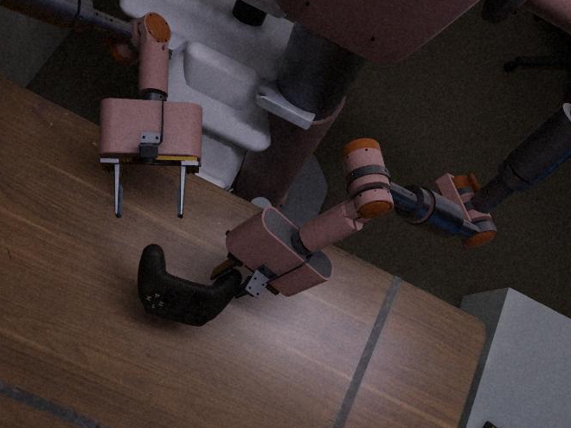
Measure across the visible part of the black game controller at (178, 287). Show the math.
True size ≈ 14.8 cm
Opposite edges: (137, 274), (229, 303)
Size in pixels = √((229 - 137)² + (303 - 274)²) = 96 px
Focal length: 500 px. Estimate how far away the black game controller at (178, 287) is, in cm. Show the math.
Distance = focal length · true size / size in pixels = 500 · 14.8 / 96 = 77.1 cm
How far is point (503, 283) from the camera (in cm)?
203.5
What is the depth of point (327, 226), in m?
0.662
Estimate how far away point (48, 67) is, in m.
1.839
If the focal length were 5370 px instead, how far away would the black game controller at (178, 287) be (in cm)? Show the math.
Distance = focal length · true size / size in pixels = 5370 · 14.8 / 96 = 827.9 cm
